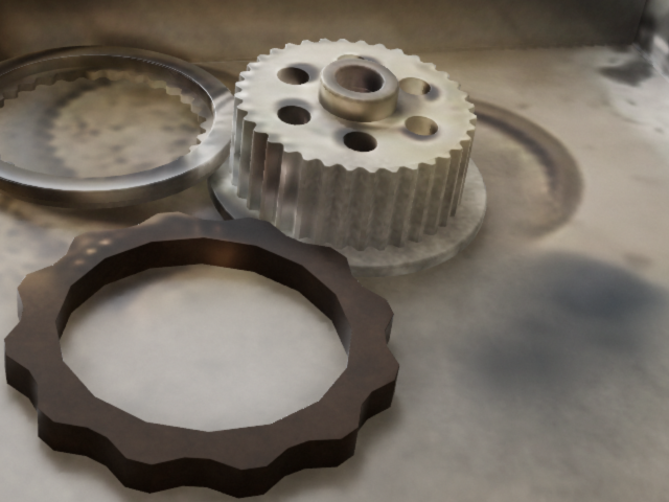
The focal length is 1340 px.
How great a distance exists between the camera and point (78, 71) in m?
0.54

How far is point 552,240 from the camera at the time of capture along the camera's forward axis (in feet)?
1.60

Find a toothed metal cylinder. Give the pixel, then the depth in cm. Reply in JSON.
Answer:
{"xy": [342, 154], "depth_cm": 44.9}

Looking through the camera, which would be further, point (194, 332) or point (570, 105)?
point (570, 105)

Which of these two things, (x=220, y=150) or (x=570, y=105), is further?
(x=570, y=105)

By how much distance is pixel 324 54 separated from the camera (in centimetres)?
50.4

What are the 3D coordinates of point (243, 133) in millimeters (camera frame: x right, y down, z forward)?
(-32, -41, 464)

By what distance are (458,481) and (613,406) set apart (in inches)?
2.52

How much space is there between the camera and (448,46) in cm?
59.8

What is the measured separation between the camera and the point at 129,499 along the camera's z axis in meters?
0.36

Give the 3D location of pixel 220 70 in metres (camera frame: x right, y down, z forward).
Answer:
(-0.048, -0.076, 0.560)

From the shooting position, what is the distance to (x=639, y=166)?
53.7 cm

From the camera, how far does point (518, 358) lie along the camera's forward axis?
1.418 ft

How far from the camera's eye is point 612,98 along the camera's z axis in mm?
580

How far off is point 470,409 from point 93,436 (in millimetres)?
115

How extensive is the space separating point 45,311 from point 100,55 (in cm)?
16.4

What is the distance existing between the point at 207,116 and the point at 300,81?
0.140 feet

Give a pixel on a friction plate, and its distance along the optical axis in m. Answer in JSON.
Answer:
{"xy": [156, 453], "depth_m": 0.365}
